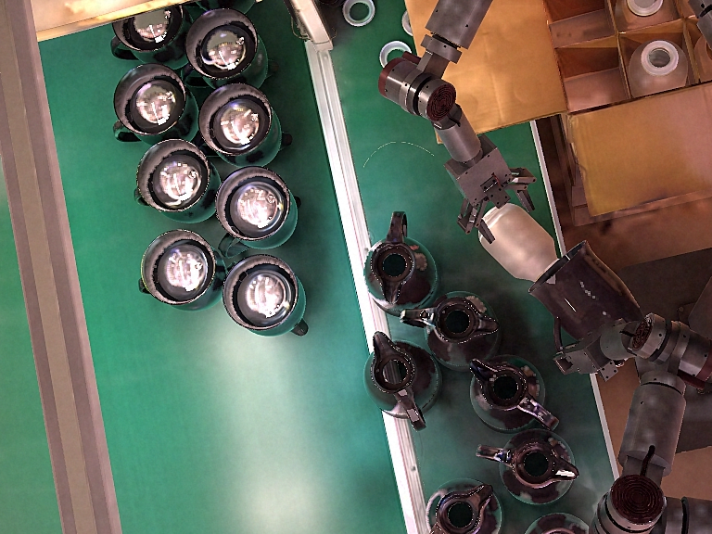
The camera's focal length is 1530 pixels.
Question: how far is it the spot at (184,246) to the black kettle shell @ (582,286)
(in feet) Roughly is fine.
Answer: Looks like 2 ft.

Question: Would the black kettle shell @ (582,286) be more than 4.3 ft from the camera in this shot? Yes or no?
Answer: yes

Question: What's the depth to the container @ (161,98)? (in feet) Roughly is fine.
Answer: It's roughly 9 ft from the lens.

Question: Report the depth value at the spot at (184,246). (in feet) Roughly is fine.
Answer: Somewhere near 9 ft.

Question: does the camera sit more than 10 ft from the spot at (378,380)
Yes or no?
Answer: no

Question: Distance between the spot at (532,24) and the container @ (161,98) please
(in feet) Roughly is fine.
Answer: I get 2 ft.

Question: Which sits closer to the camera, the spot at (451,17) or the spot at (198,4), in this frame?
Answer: It looks like the spot at (451,17) is nearer.

